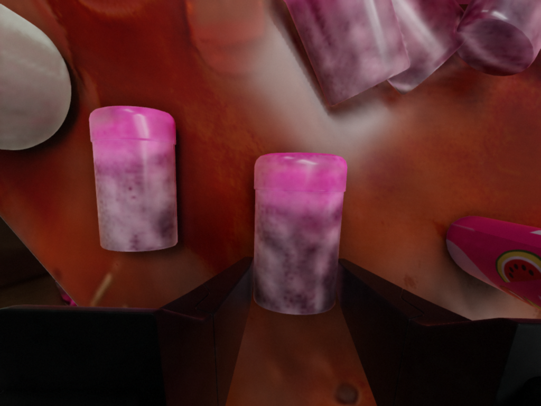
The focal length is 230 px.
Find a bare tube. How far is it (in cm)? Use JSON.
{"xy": [305, 222], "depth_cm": 8.7}
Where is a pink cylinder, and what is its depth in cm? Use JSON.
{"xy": [500, 266], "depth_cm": 9.0}
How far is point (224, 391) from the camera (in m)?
0.068
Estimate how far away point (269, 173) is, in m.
0.088
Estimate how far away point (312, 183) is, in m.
0.085
